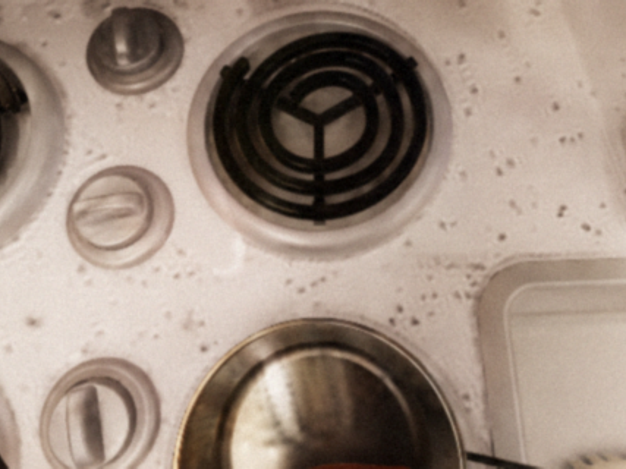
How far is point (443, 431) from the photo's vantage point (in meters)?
0.161

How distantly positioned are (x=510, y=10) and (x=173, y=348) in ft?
0.815

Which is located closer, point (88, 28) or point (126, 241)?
point (126, 241)

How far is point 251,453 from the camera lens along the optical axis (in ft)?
0.595

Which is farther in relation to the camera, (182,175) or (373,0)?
(373,0)

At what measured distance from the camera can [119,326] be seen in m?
0.217

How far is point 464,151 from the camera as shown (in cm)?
22.9

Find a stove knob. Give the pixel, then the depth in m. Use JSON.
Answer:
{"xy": [72, 434], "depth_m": 0.185}

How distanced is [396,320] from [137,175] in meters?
0.146

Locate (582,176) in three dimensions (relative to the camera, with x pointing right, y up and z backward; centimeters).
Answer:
(13.2, 2.8, -22.3)

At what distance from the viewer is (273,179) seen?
0.694 feet

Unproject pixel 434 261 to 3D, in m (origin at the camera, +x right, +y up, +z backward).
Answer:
(0.058, -0.013, -0.216)

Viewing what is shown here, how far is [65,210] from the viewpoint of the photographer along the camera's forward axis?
234 millimetres

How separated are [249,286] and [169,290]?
0.128 feet

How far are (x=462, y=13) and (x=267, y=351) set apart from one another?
206 millimetres

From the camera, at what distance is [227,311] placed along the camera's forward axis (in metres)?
0.216

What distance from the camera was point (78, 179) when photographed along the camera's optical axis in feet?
0.779

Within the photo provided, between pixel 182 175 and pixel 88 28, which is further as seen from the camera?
pixel 88 28
